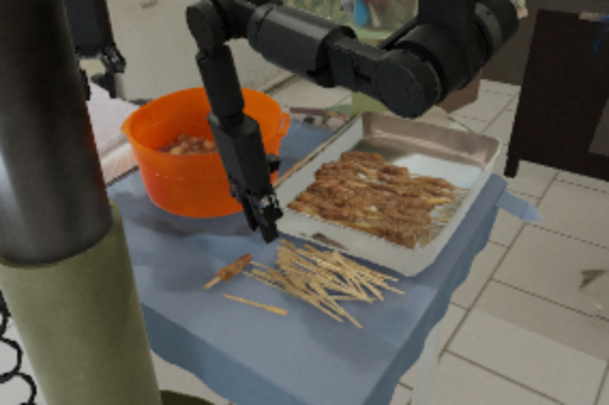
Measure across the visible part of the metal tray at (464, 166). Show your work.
True span ≈ 31.7 cm
Edge pixels: (304, 155), (467, 211)
Span in the image = √((467 - 304)² + (211 - 155)²) = 172 px
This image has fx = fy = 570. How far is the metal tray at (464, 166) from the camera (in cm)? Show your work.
Depth = focal length × true span / span in the image = 570 × 31.7 / 172 = 105.1 cm
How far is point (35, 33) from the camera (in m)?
0.506
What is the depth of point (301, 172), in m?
1.093
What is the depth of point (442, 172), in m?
1.146
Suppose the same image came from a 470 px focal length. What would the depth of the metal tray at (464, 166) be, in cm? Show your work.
Depth = focal length × true span / span in the image = 470 × 31.7 / 172 = 86.6 cm
